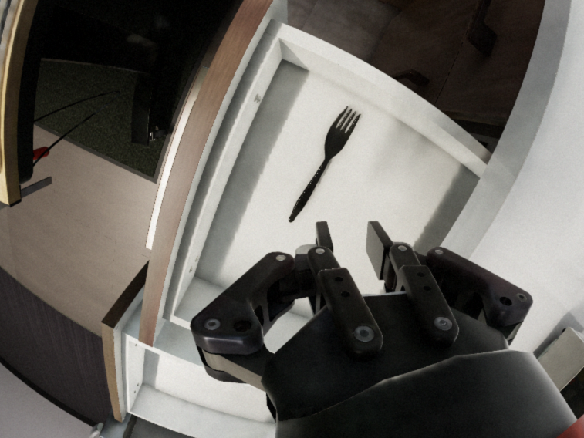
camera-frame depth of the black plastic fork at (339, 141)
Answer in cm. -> 28
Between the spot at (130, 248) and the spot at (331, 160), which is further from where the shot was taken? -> spot at (130, 248)
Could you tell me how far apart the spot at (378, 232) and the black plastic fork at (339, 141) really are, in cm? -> 16
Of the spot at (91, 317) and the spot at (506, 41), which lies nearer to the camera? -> spot at (506, 41)
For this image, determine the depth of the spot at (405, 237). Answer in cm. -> 33
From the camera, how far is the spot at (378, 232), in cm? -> 15
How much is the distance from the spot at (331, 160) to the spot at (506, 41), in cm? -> 26
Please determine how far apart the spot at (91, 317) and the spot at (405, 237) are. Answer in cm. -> 190
